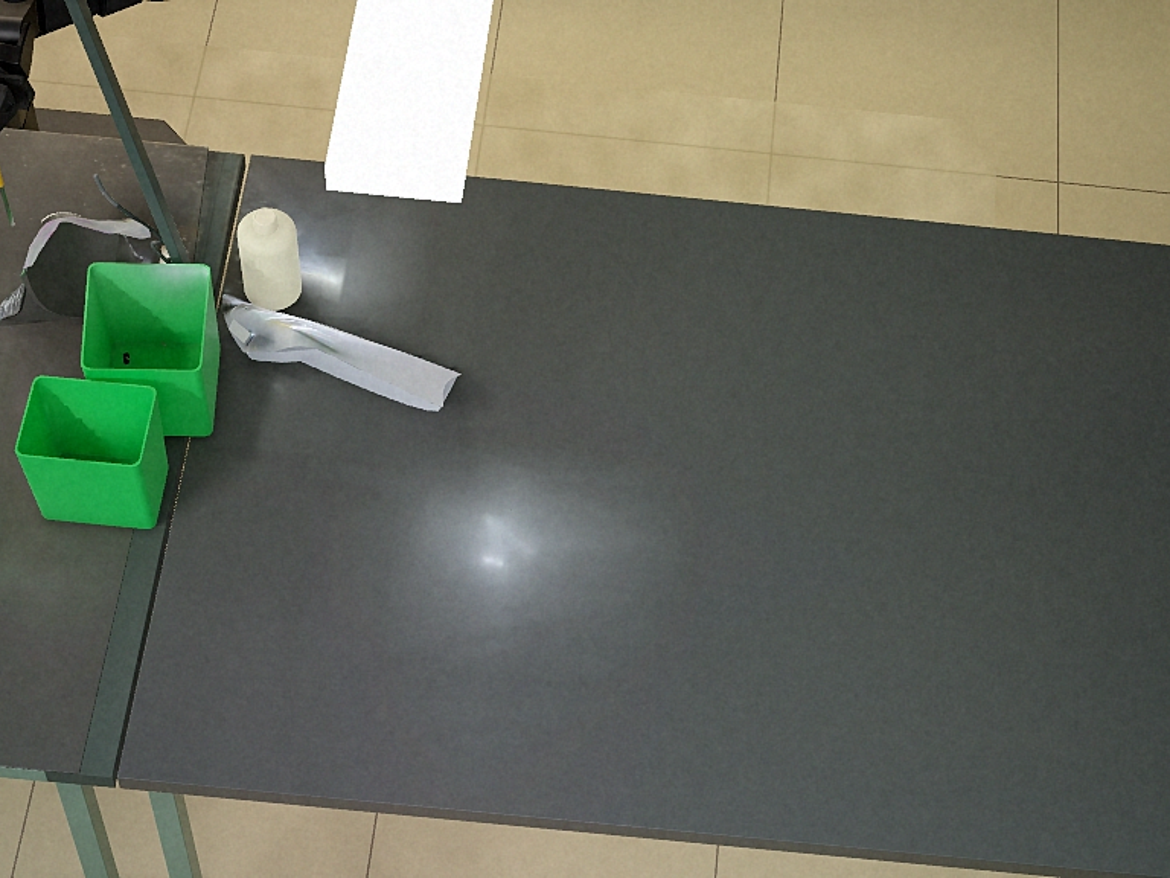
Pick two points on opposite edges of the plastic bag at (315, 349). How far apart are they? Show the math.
True size ≈ 38.8 cm
Opposite edges: (227, 322), (449, 392)
Size in the image = √((449 - 227)² + (392 - 322)²) = 233 px
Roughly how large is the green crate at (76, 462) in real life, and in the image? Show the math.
True size ≈ 24.7 cm
Opposite edges: (16, 444), (167, 459)
Size in the image = √((167 - 16)² + (459 - 444)²) = 152 px
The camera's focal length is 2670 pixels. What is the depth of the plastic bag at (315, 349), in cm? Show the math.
Depth = focal length × true size / size in the image = 2670 × 38.8 / 233 = 444.6 cm
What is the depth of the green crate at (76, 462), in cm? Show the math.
Depth = focal length × true size / size in the image = 2670 × 24.7 / 152 = 433.9 cm
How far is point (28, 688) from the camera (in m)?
4.03
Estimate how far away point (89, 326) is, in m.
4.18
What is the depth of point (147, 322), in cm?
433.9
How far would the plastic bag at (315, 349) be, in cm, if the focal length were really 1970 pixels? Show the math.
Depth = focal length × true size / size in the image = 1970 × 38.8 / 233 = 328.1 cm
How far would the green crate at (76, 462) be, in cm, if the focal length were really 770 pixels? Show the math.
Depth = focal length × true size / size in the image = 770 × 24.7 / 152 = 125.1 cm
